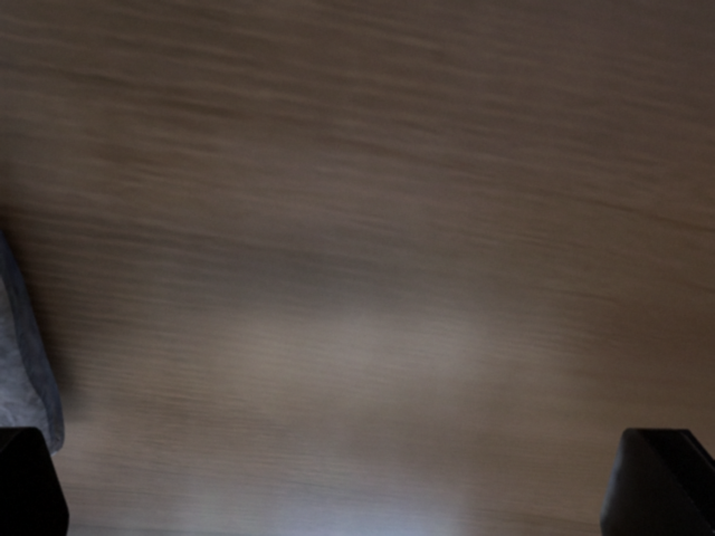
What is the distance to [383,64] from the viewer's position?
0.116 meters

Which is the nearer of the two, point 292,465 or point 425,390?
point 425,390

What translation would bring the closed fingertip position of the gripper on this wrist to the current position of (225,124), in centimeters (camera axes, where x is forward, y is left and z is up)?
(4.5, 3.0, 6.1)

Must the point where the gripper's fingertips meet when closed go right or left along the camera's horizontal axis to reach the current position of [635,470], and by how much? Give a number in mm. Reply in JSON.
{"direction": "right", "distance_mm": 39}

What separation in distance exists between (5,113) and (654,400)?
233mm

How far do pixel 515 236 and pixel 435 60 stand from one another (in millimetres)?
57

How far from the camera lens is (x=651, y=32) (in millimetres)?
113

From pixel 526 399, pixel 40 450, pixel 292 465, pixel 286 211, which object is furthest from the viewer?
pixel 292 465

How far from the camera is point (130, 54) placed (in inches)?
4.53

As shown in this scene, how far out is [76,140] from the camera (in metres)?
0.127

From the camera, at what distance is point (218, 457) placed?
0.697 feet

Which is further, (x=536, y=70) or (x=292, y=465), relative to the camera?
(x=292, y=465)

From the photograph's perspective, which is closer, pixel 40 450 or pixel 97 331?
pixel 40 450

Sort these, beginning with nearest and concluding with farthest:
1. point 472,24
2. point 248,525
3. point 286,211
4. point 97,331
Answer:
1. point 472,24
2. point 286,211
3. point 97,331
4. point 248,525

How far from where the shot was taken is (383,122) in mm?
125

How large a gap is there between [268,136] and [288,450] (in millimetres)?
139

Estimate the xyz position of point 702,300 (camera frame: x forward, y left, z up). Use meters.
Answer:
(0.161, -0.113, -0.011)

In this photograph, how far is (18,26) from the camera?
111 mm

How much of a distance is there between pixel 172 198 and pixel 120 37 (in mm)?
42

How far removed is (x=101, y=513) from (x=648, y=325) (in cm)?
25.7

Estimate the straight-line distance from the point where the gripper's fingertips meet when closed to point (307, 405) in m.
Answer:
0.117

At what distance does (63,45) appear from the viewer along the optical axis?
114 millimetres

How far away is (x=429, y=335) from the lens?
0.170 metres

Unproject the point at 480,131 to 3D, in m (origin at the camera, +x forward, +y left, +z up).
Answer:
(0.126, -0.032, 0.035)

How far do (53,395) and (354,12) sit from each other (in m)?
0.159

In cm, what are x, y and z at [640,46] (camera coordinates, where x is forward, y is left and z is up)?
(11.4, -6.6, 5.2)

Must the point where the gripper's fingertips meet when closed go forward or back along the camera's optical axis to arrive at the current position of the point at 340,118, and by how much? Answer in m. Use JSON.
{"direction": "forward", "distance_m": 0.045}
